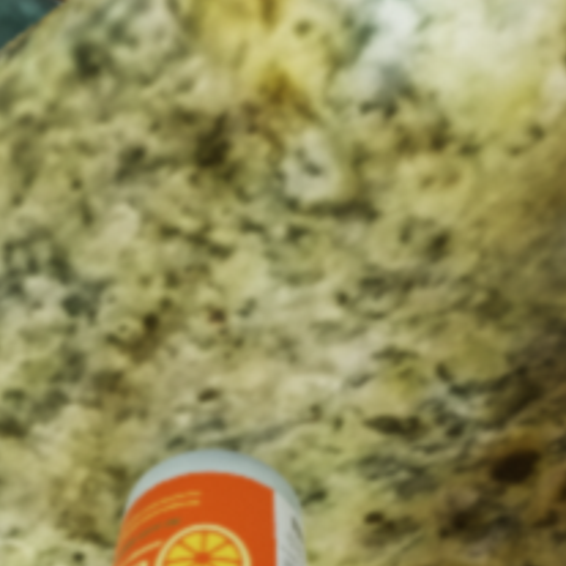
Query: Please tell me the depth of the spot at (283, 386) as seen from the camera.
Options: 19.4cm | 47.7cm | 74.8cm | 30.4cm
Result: 19.4cm
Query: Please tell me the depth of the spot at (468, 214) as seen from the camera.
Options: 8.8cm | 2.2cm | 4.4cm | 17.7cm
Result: 17.7cm
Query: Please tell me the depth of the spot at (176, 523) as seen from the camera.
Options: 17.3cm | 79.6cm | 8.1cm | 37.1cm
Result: 17.3cm
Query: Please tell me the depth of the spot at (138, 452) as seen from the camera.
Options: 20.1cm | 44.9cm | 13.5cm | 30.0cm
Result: 20.1cm
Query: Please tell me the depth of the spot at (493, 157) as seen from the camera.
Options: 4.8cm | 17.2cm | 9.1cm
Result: 17.2cm
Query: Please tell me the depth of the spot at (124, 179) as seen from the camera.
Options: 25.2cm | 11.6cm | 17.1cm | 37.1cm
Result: 17.1cm
